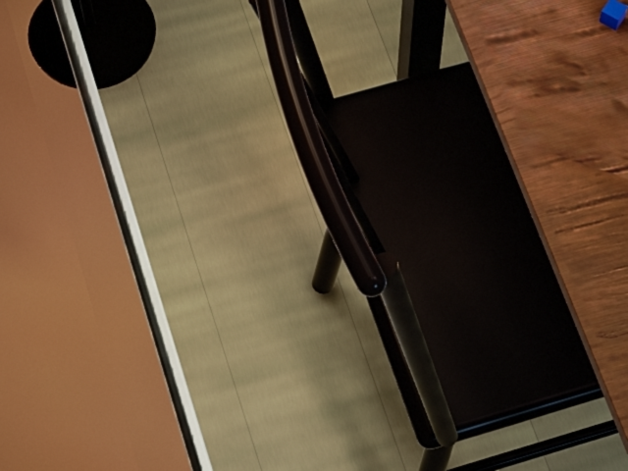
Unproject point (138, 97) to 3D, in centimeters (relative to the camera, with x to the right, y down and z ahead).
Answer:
(-25.4, -20.0, 262.7)

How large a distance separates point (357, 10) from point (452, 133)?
658mm

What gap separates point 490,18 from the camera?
1798 millimetres

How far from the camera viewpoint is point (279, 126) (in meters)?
2.605

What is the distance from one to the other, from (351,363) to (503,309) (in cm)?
49.7

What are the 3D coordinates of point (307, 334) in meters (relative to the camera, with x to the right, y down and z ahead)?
(-0.009, 0.134, 2.463)

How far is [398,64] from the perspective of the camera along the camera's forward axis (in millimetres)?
2195

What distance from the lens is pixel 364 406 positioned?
241.7 cm

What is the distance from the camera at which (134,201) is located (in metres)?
2.553

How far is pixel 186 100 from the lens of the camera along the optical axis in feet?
8.612

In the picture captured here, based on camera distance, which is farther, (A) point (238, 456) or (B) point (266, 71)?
(B) point (266, 71)

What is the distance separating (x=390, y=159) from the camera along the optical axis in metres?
2.064

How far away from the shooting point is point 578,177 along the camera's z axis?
67.69 inches

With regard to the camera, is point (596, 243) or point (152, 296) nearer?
point (596, 243)

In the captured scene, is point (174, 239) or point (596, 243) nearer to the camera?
point (596, 243)

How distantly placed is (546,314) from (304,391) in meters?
0.535

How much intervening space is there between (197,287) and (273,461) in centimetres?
27.4
